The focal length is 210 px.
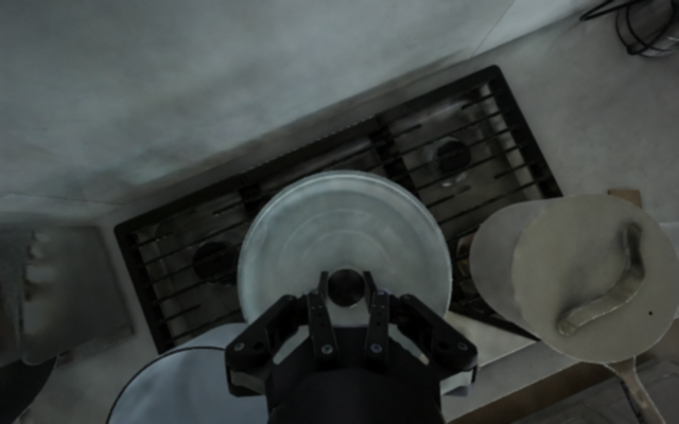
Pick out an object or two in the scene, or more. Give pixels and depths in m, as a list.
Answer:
- lid (615, 284): 0.230 m
- stove grate (316, 149): 0.389 m
- white saucepan (497, 268): 0.287 m

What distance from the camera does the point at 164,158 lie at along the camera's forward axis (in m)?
0.344

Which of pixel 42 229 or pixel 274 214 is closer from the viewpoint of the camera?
pixel 274 214

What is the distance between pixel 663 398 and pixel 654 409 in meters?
1.610

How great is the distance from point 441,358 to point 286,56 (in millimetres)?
321

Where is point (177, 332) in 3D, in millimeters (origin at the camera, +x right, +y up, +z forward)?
(-311, -231, 412)

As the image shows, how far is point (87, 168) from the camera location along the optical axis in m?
0.294

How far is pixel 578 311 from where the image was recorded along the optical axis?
0.245 m

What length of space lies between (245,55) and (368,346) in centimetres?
29.3

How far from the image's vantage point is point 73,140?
0.245m

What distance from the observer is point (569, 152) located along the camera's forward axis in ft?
1.413

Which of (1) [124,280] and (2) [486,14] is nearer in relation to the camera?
(2) [486,14]

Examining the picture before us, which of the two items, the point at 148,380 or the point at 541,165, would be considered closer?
the point at 148,380

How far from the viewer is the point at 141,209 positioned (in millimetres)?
432

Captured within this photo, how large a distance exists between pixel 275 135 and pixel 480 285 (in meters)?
0.439

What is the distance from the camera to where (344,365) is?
0.109 meters

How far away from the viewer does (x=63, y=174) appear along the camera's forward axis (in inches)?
11.29

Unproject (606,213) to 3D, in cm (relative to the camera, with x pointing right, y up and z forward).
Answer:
(32.4, -0.2, 26.1)
